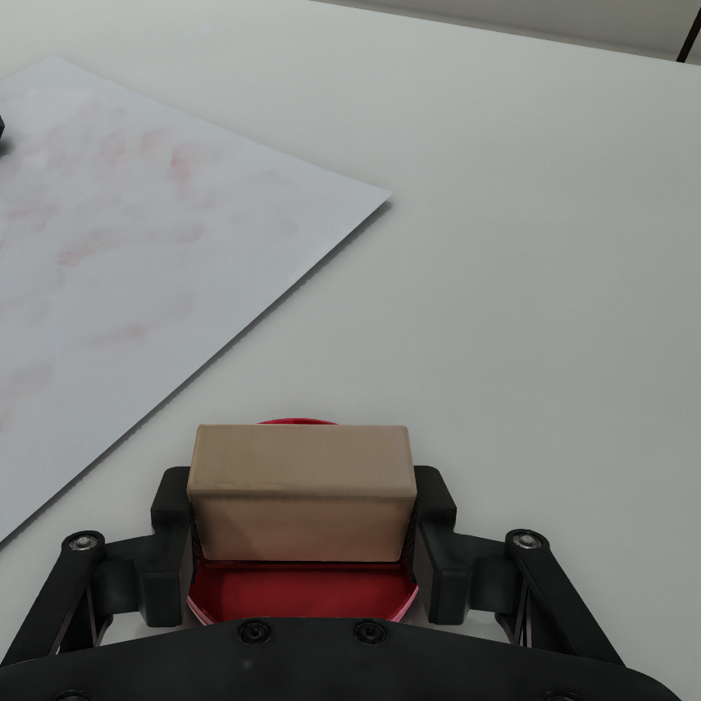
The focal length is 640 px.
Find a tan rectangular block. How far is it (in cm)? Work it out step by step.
Pixel: (330, 525)
Endpoints: (188, 496), (416, 496)
Size in pixels = 416 - 188 = 228 px
Actual size ≈ 4.5 cm
Depth = focal length × actual size / size in pixels = 640 × 4.5 / 228 = 12.6 cm
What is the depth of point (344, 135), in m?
0.296
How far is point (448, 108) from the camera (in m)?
0.313
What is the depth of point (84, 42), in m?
0.363
